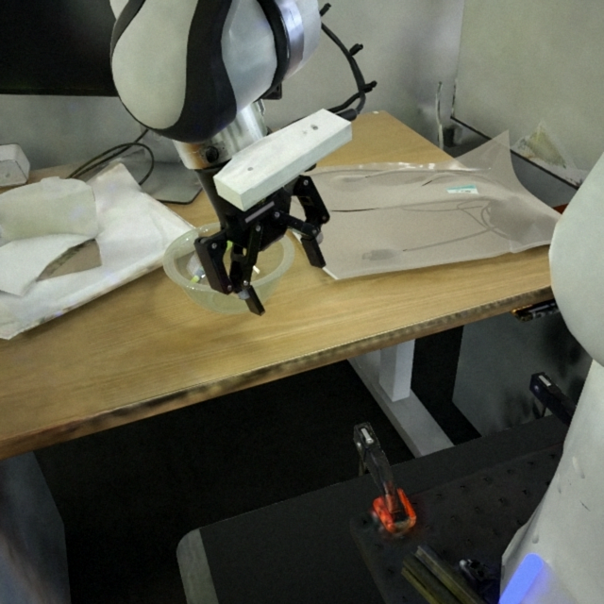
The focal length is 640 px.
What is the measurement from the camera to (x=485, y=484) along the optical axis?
0.602 metres

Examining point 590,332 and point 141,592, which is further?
point 141,592

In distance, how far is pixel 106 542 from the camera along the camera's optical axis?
1.403 m

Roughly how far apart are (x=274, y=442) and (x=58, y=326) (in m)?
0.854

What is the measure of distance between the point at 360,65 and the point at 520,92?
383 millimetres

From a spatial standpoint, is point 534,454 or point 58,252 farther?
point 58,252

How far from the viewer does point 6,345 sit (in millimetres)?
841

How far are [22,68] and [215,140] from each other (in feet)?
2.372

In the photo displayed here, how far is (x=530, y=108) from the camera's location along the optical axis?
1281 mm

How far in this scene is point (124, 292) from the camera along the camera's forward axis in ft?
3.056

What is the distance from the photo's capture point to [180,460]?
1.580 m

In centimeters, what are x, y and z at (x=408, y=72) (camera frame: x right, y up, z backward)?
(25.6, 55.4, -154.0)

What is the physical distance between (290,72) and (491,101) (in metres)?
1.004

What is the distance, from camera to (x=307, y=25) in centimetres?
49.2

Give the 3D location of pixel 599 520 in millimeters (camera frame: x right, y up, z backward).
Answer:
(174, -128, -373)

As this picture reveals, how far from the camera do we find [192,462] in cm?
157.2

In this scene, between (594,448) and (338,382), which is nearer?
(594,448)
